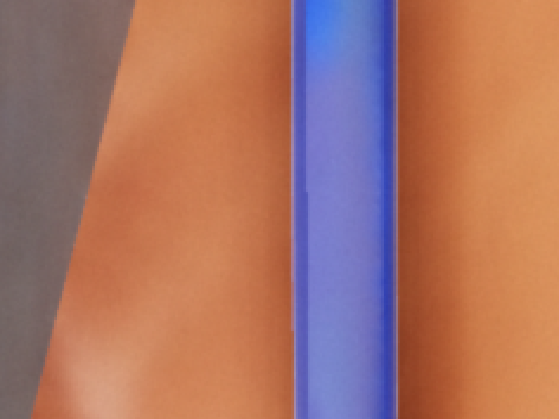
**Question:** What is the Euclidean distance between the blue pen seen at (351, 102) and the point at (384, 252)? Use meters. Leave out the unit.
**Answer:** 0.014

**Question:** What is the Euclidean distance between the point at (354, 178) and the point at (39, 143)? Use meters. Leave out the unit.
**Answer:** 0.079

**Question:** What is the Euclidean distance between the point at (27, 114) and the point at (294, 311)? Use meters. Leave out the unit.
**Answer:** 0.087

